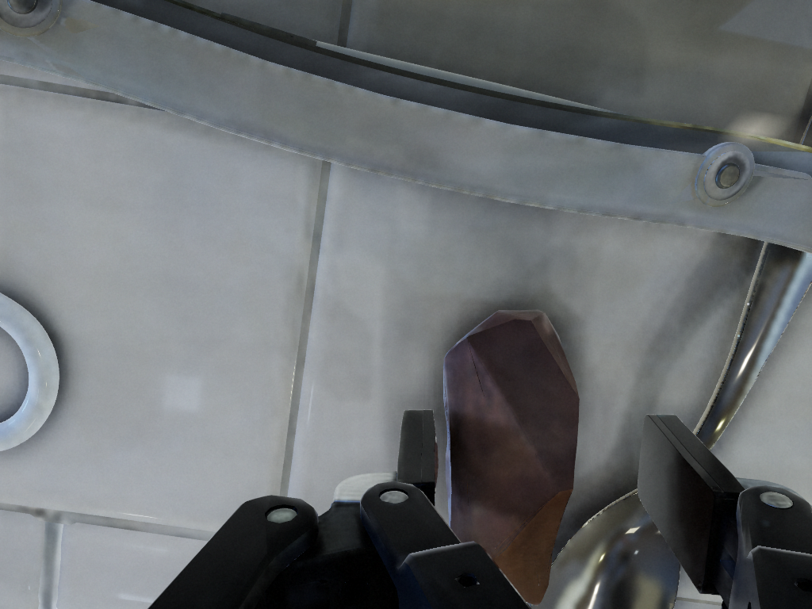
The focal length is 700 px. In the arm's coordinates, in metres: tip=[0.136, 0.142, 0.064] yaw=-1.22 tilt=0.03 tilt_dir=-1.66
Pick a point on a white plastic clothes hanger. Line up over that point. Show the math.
White plastic clothes hanger: pixel (40, 347)
Going straight down, the gripper lands at: (522, 417)
Offset right in the picture ≈ -0.120 m
Offset up in the picture ≈ 0.021 m
Picture right, in the arm's axes = (cos(yaw), sin(yaw)) = (cos(-1.22), sin(-1.22)) = (0.344, -0.939)
Picture up, in the arm's axes = (-sin(yaw), cos(yaw)) = (0.939, 0.344)
Move = offset right × picture right + offset up × picture up = -0.120 × (0.344, -0.939) + 0.021 × (0.939, 0.344) = (-0.022, 0.120) m
Target = tip + move = (0.136, 0.142) + (-0.022, 0.120) = (0.114, 0.262) m
Length of the move = √((-0.022)² + 0.120²) = 0.122 m
Lined up before moving (within 0.02 m)? 0.122 ≥ 0.02, so no
